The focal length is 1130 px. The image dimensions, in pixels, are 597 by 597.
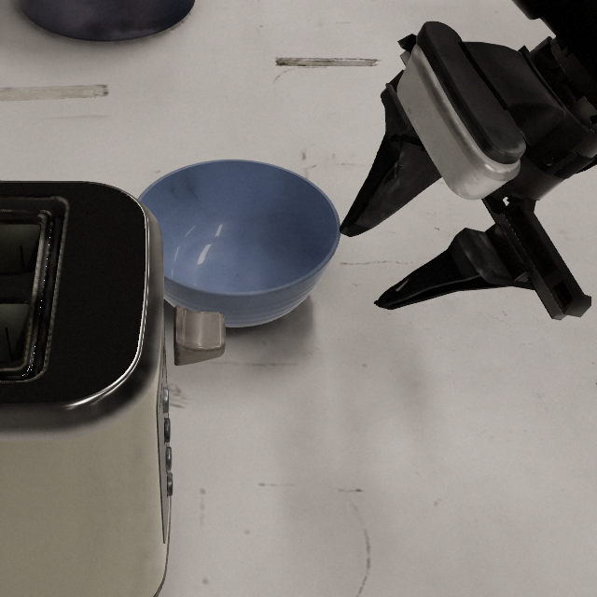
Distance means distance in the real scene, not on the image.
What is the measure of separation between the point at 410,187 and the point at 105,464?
0.774ft

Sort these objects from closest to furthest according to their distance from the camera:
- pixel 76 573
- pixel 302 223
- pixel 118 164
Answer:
pixel 76 573 < pixel 302 223 < pixel 118 164

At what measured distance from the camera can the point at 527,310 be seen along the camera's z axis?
75.5 centimetres

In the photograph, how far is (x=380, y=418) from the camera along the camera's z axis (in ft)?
2.23

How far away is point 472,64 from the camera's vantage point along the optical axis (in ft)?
1.61

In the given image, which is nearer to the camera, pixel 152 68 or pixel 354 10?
pixel 152 68

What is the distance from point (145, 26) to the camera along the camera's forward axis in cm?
96.6

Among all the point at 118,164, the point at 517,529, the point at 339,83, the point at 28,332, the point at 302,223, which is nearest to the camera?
the point at 28,332

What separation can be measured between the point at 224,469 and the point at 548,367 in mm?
221

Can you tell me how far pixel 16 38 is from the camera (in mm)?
966

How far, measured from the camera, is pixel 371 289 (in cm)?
76.2

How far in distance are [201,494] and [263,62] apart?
0.45m

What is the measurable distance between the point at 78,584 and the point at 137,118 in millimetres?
471

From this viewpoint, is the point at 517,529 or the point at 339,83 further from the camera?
the point at 339,83

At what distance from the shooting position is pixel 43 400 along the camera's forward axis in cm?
43.1

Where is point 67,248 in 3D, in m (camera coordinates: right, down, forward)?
(-0.102, -0.022, 0.496)

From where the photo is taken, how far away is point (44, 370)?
44.2cm

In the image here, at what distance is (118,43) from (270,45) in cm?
13.0

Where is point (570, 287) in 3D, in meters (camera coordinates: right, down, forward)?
(0.126, -0.005, 0.522)

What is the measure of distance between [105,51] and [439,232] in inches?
13.59

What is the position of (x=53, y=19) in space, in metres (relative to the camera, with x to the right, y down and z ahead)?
(-0.208, -0.237, 0.958)

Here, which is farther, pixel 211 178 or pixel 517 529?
pixel 211 178

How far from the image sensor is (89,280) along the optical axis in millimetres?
482
